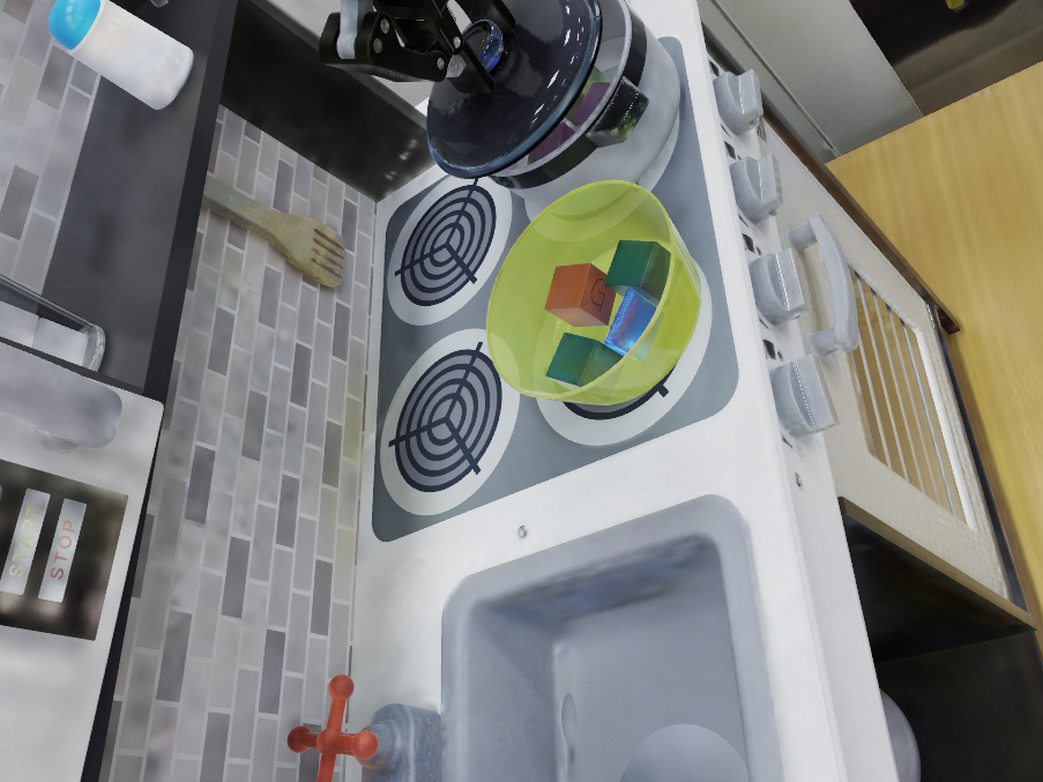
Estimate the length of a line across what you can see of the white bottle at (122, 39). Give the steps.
Physical size ≈ 3.2 cm
Opposite edges: (101, 75), (136, 16)
Size in pixels = √((136 - 101)² + (75 - 16)²) = 69 px
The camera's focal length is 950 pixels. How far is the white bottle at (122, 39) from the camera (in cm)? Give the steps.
Distance from the camera = focal length · physical size / size in pixels = 950 · 3.2 / 69 = 44.1 cm
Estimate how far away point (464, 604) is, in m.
0.50
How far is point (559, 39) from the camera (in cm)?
47.2
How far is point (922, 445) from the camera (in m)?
0.72
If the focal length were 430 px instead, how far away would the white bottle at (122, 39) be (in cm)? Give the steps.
Distance from the camera = focal length · physical size / size in pixels = 430 · 3.2 / 69 = 19.9 cm
